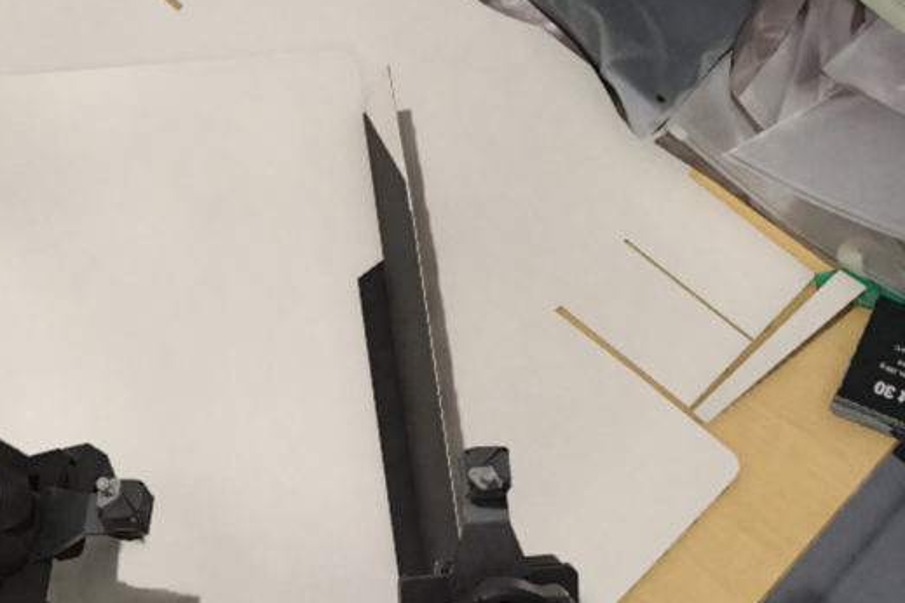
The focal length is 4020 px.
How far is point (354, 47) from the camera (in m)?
2.58
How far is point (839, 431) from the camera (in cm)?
247.6
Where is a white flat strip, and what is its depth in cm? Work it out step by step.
Pixel: (850, 288)
Opposite edges: (702, 420), (852, 279)
Size in the image = √((852 - 702)² + (420 - 279)²) = 206 px
Actual size ≈ 13.5 cm
Depth = focal length × actual size / size in the image = 4020 × 13.5 / 206 = 263.4 cm
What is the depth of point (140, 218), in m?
2.52
